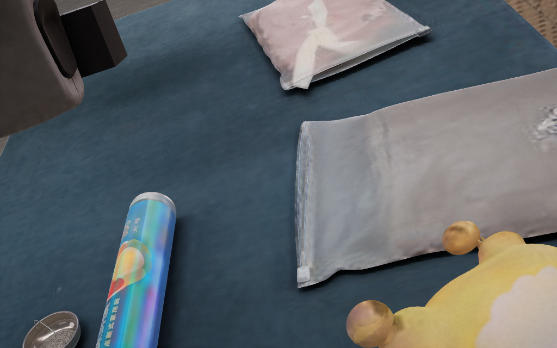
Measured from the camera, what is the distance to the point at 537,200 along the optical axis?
505mm

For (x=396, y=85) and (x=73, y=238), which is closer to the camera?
(x=73, y=238)

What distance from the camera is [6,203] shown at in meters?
0.79

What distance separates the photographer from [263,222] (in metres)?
0.62

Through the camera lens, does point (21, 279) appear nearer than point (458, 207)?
No

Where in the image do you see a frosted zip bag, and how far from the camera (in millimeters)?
[361, 25], 829 millimeters

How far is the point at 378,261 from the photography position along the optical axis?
0.52 metres

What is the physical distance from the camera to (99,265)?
642 millimetres

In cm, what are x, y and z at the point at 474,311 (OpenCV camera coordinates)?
(10.1, 7.1, 34.0)

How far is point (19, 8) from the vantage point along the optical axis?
222 millimetres

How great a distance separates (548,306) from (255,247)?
1.001 ft

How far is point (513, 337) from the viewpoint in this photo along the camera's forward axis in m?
0.32

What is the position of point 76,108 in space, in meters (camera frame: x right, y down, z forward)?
(-0.290, -0.094, 0.949)

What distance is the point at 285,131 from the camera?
731mm

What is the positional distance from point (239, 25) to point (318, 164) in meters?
0.44

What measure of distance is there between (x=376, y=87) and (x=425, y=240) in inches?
10.83

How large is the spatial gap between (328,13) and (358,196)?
381 mm
